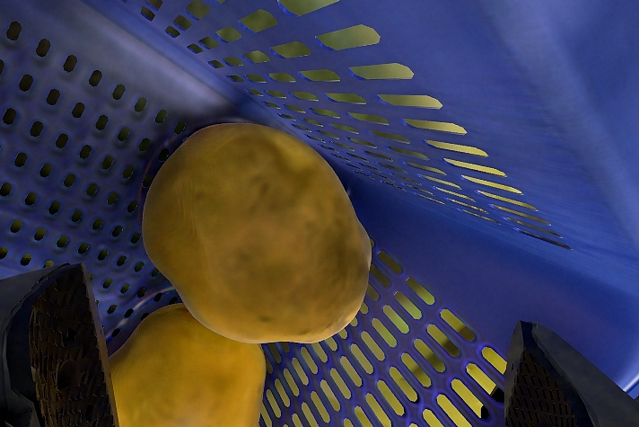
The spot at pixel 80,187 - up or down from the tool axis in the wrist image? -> up
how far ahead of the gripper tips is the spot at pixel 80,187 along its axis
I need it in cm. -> 3.4
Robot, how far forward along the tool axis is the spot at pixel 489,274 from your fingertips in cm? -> 1.9
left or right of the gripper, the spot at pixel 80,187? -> left
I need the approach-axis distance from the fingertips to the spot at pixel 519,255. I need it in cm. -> 1.1
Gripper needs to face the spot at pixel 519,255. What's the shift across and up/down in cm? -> right by 6.5; up by 1.5
